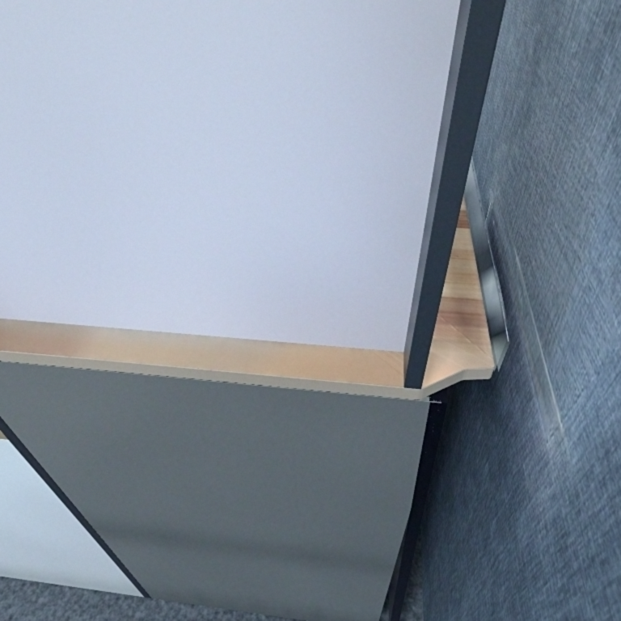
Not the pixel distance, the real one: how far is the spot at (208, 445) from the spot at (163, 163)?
It's about 23.5 cm.

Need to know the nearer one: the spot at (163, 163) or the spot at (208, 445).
The spot at (163, 163) is in front.

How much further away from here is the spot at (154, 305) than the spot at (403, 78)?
About 12.2 cm.

